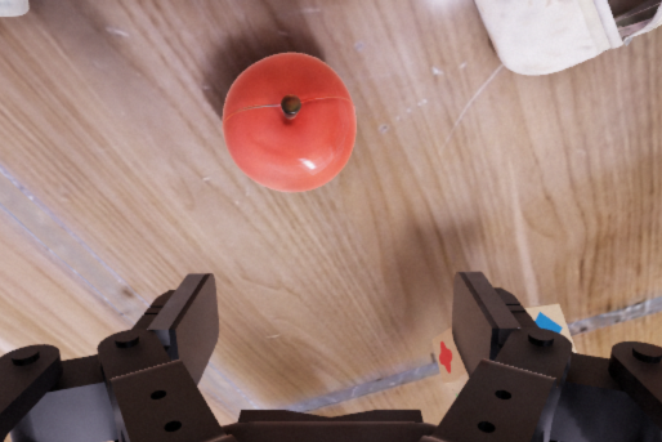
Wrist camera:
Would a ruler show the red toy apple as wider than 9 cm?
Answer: No.
